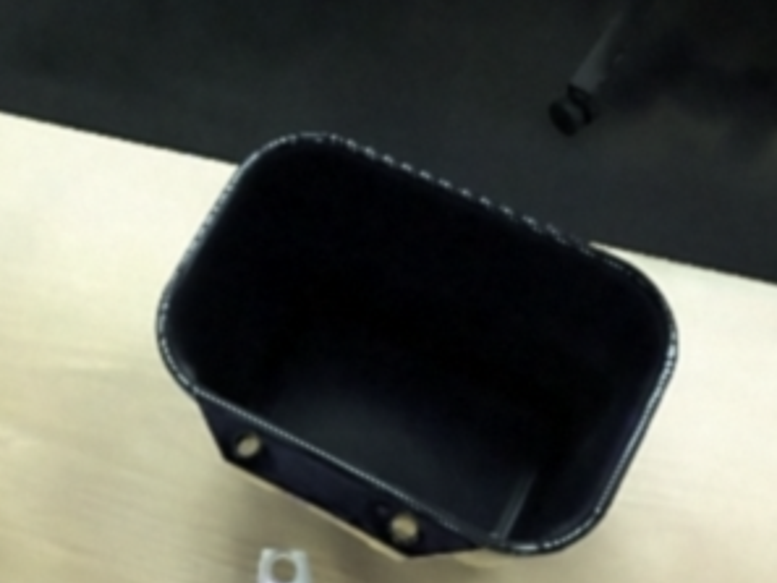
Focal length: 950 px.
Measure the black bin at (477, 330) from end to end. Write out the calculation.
Physical span ≈ 19.3 cm
Edge pixels: (183, 258), (630, 464)
Apparent span = √((630 - 183)² + (464 - 258)²) = 492 px
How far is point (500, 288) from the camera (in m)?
0.437
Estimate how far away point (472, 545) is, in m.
0.348
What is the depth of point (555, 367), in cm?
48.2
